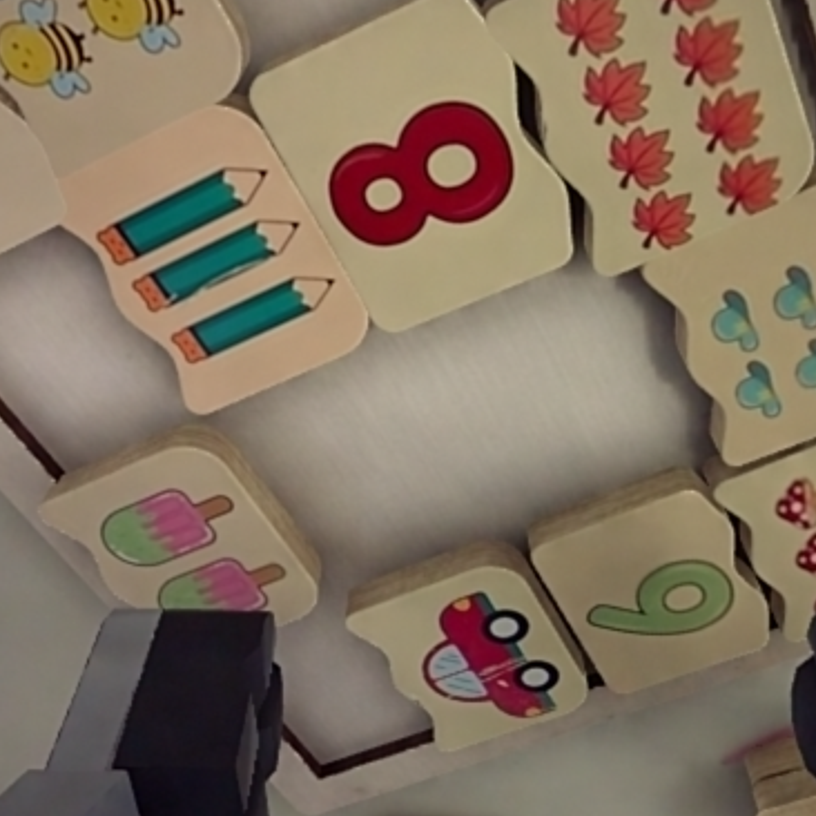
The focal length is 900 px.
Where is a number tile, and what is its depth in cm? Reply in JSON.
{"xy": [600, 560], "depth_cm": 13.2}
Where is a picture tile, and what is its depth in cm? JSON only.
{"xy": [661, 79], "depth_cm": 9.9}
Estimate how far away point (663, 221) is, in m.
0.107
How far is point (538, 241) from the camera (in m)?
0.108
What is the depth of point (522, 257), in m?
0.109
